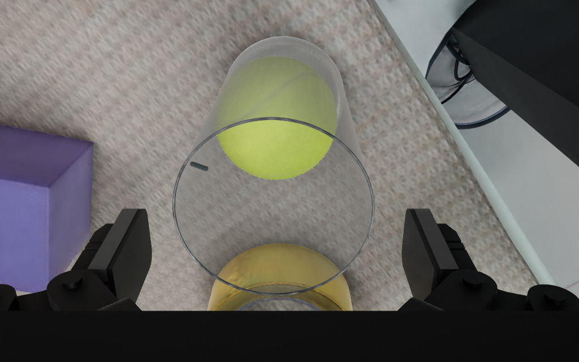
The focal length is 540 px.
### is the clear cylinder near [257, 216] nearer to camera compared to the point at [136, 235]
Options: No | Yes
No

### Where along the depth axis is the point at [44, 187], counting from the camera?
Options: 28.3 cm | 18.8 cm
28.3 cm

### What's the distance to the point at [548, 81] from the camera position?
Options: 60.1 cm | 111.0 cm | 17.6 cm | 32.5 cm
60.1 cm

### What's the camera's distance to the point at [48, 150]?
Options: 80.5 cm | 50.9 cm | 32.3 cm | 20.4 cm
32.3 cm

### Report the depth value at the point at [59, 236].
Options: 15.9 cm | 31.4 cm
31.4 cm

